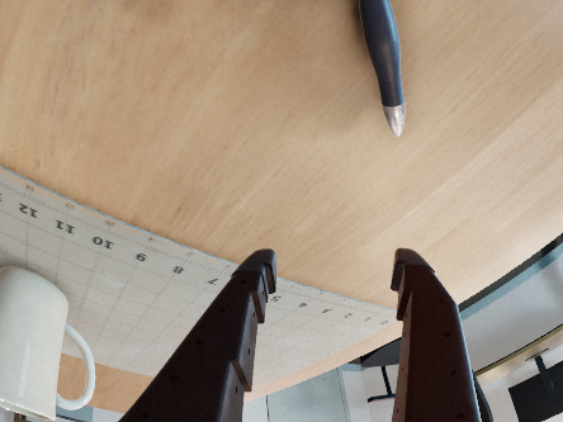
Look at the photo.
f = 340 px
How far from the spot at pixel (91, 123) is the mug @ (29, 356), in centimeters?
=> 16.2
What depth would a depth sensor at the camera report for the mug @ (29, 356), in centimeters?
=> 16.5
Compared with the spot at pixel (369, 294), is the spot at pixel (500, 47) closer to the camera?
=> yes
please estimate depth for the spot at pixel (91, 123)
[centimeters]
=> 12.8
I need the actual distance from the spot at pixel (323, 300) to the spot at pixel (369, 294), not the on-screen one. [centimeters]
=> 3.8
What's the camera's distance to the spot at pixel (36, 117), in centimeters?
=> 12.1
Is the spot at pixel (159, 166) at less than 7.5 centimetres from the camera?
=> no
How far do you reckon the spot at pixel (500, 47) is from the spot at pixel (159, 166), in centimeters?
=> 16.3
